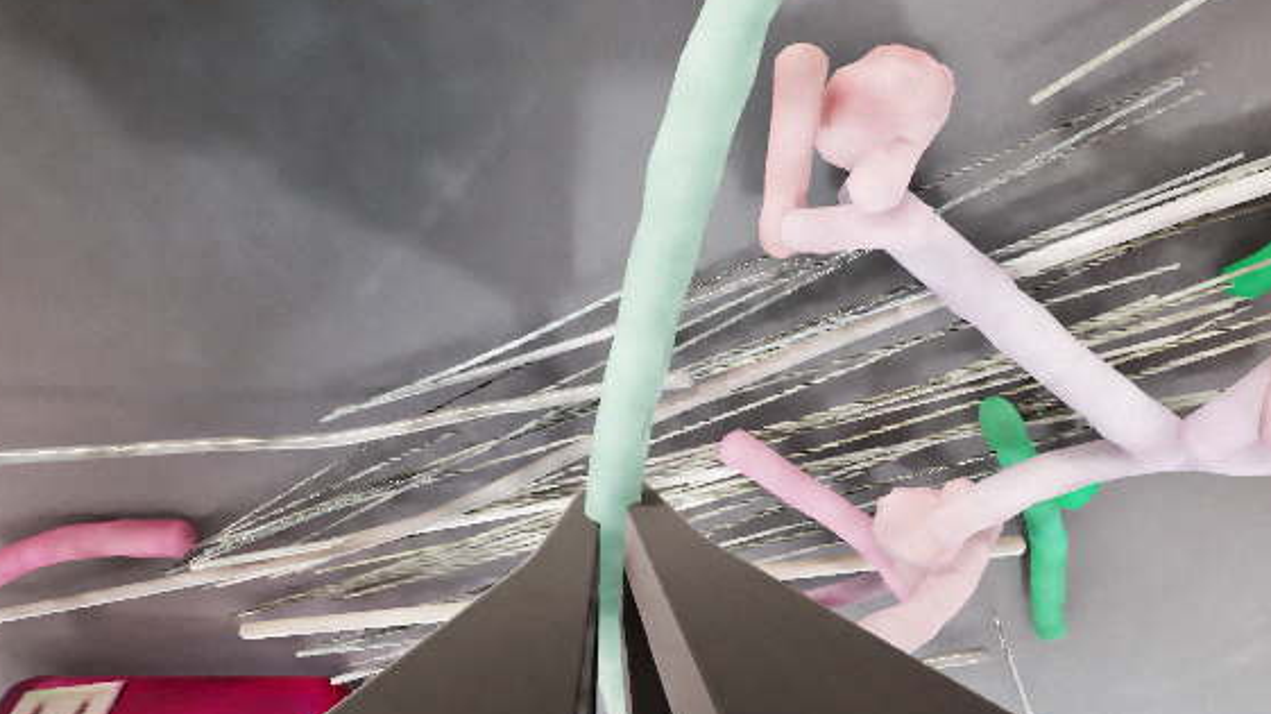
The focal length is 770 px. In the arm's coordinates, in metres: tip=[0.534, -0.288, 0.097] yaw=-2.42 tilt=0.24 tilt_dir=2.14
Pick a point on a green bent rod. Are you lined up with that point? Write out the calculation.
Green bent rod: at (1045, 542)
Where the gripper would land: (609, 392)
Error right in the image ≈ 0.097 m
Error up in the image ≈ -0.041 m
Image right, in the arm's axes = (cos(yaw), sin(yaw)) = (cos(-2.42), sin(-2.42)) = (-0.751, -0.661)
Image up, in the arm's axes = (-sin(yaw), cos(yaw)) = (0.661, -0.751)
Move = error right × image right + error up × image up = 0.097 × (-0.751, -0.661) + (-0.041) × (0.661, -0.751) = (-0.100, -0.033) m
New position = tip + move = (0.534, -0.288) + (-0.100, -0.033) = (0.434, -0.321) m
Length of the move = √((-0.100)² + (-0.033)²) = 0.105 m
Lined up (within 0.02 m)? 0.105 ≥ 0.02, so no
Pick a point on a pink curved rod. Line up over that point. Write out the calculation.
Pink curved rod: at (150, 538)
Where the gripper would land: (609, 392)
Error right in the image ≈ -0.108 m
Error up in the image ≈ -0.053 m
Image right, in the arm's axes = (cos(yaw), sin(yaw)) = (cos(-2.42), sin(-2.42)) = (-0.751, -0.661)
Image up, in the arm's axes = (-sin(yaw), cos(yaw)) = (0.661, -0.751)
Move = error right × image right + error up × image up = -0.108 × (-0.751, -0.661) + (-0.053) × (0.661, -0.751) = (0.046, 0.111) m
New position = tip + move = (0.534, -0.288) + (0.046, 0.111) = (0.580, -0.177) m
Length of the move = √(0.046² + 0.111²) = 0.120 m
Lined up before the move (within 0.02 m)? 0.120 ≥ 0.02, so no
